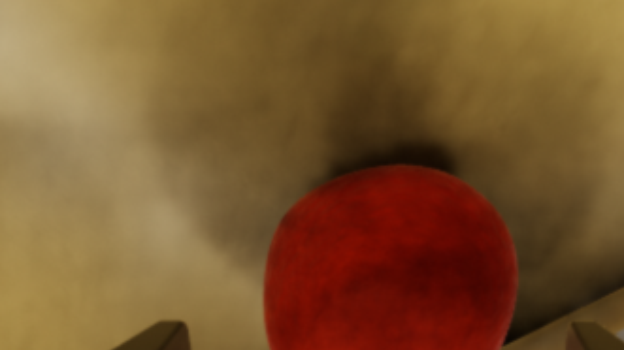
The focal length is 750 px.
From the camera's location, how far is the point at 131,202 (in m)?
0.154

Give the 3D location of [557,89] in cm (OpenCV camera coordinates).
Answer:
(4.2, -1.5, 12.7)

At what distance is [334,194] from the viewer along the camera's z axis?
0.125 m

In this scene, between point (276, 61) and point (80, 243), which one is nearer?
point (276, 61)

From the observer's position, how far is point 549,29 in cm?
12.0

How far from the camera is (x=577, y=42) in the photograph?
12.1 cm

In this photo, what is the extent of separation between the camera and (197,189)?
150 mm

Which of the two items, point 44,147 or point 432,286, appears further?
point 44,147

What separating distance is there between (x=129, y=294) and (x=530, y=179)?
3.60 inches

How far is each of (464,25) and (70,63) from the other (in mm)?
66

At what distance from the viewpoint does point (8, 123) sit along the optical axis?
14.3 cm

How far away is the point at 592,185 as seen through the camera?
14.0 centimetres

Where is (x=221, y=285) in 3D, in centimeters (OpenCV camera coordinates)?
(-1.9, 2.4, 16.8)

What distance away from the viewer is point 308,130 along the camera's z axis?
0.453 ft

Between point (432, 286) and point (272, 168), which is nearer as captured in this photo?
point (432, 286)

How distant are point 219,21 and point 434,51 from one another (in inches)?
1.39

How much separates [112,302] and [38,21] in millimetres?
70
